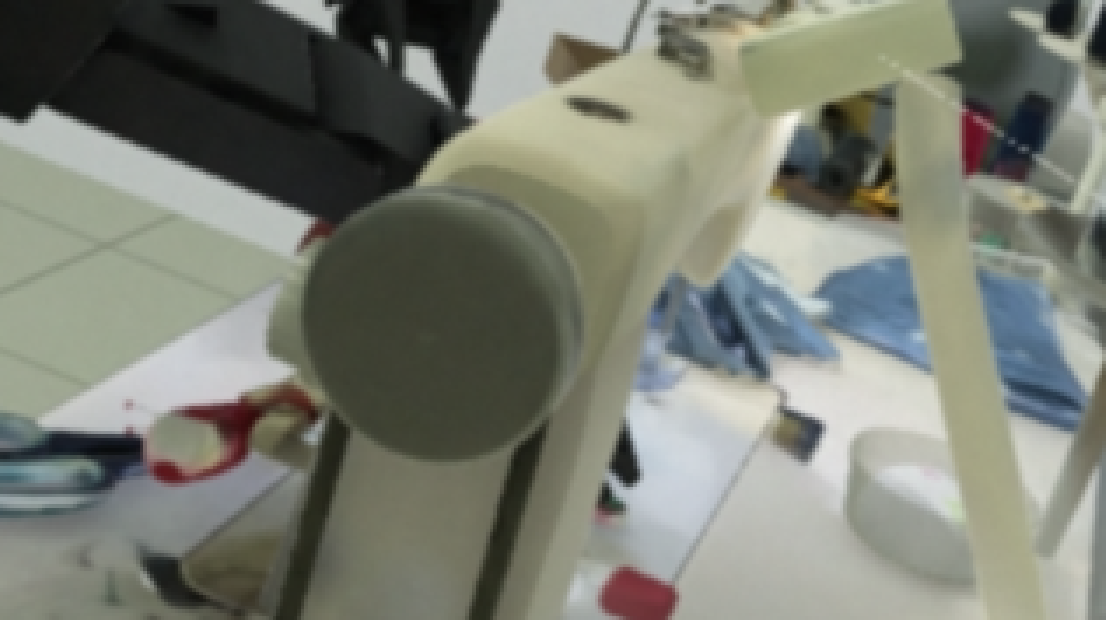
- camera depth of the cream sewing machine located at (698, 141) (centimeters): 83.2
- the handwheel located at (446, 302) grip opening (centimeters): 9.6
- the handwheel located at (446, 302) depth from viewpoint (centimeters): 66.9
